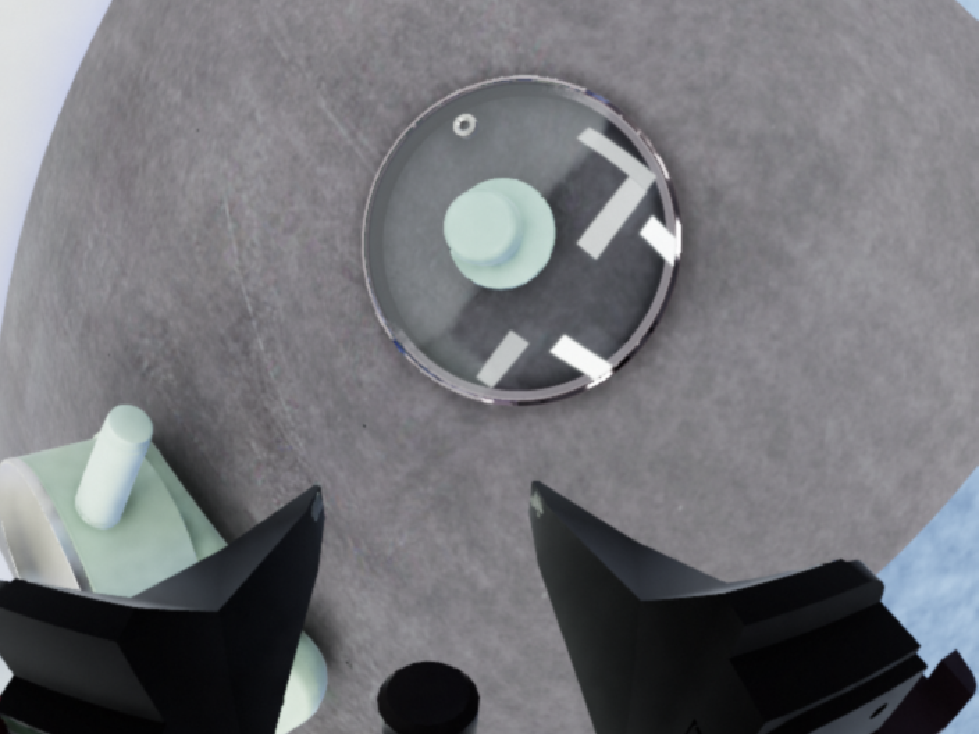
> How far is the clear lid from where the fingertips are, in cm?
10.7 centimetres
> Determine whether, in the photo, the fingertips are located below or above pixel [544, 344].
below
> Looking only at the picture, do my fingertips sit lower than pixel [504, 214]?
yes
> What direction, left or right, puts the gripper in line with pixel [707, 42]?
right
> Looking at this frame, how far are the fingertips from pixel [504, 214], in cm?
11.3 centimetres
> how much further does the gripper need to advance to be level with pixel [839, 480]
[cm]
3.8 centimetres
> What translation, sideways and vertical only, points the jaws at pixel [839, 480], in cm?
right: 18.9 centimetres, down: 3.7 centimetres
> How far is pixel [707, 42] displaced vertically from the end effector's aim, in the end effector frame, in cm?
up: 15.7 centimetres
